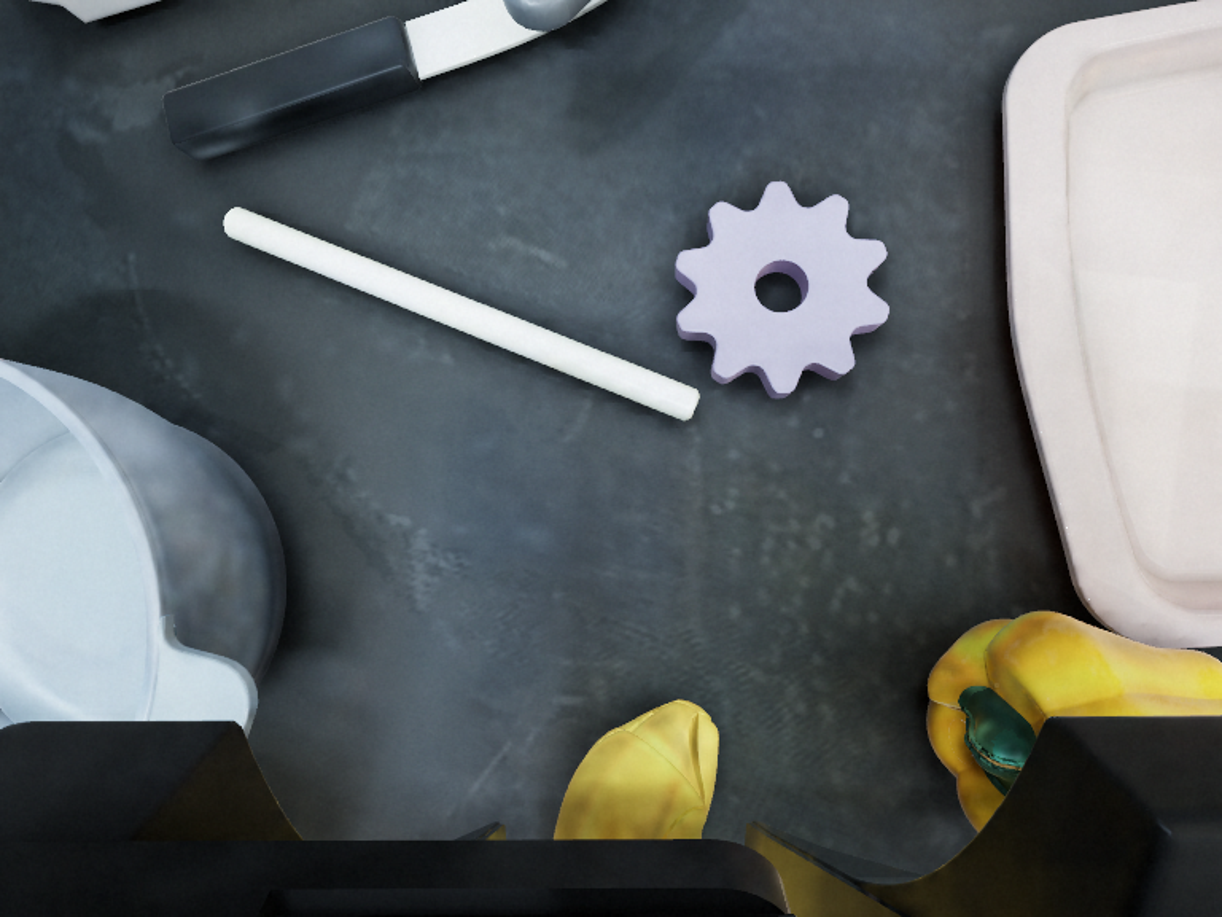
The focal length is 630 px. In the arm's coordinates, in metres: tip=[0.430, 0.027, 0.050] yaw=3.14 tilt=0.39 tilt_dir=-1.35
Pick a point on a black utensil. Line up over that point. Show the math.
Black utensil: pixel (215, 101)
Where the gripper would land: (630, 800)
Gap right in the picture ≈ -0.111 m
Gap up in the picture ≈ 0.188 m
Picture right, in the arm's axes = (cos(yaw), sin(yaw)) = (cos(3.14), sin(3.14)) = (-1.000, 0.002)
Picture up, in the arm's axes = (-sin(yaw), cos(yaw)) = (-0.002, -1.000)
Move = gap right × picture right + gap up × picture up = -0.111 × (-1.000, 0.002) + 0.188 × (-0.002, -1.000) = (0.111, -0.188) m
Goal = tip + move = (0.430, 0.027) + (0.111, -0.188) = (0.541, -0.161) m
Length of the move = √(0.111² + (-0.188)²) = 0.218 m
Lined up to begin with (within 0.02 m)? 0.218 ≥ 0.02, so no
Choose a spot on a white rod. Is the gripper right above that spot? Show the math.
White rod: pixel (643, 386)
Where the gripper would land: (630, 800)
Gap right in the picture ≈ 0.005 m
Gap up in the picture ≈ 0.106 m
Picture right, in the arm's axes = (cos(yaw), sin(yaw)) = (cos(3.14), sin(3.14)) = (-1.000, 0.002)
Picture up, in the arm's axes = (-sin(yaw), cos(yaw)) = (-0.002, -1.000)
Move = gap right × picture right + gap up × picture up = 0.005 × (-1.000, 0.002) + 0.106 × (-0.002, -1.000) = (-0.005, -0.106) m
Goal = tip + move = (0.430, 0.027) + (-0.005, -0.106) = (0.425, -0.079) m
Length of the move = √((-0.005)² + (-0.106)²) = 0.106 m
Lined up (within 0.02 m)? 0.106 ≥ 0.02, so no
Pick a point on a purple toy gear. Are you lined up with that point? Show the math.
Purple toy gear: pixel (767, 247)
Where the gripper would land: (630, 800)
Gap right in the picture ≈ 0.037 m
Gap up in the picture ≈ 0.140 m
Picture right, in the arm's axes = (cos(yaw), sin(yaw)) = (cos(3.14), sin(3.14)) = (-1.000, 0.002)
Picture up, in the arm's axes = (-sin(yaw), cos(yaw)) = (-0.002, -1.000)
Move = gap right × picture right + gap up × picture up = 0.037 × (-1.000, 0.002) + 0.140 × (-0.002, -1.000) = (-0.037, -0.140) m
Goal = tip + move = (0.430, 0.027) + (-0.037, -0.140) = (0.393, -0.113) m
Length of the move = √((-0.037)² + (-0.140)²) = 0.145 m
Lined up (within 0.02 m)? 0.145 ≥ 0.02, so no
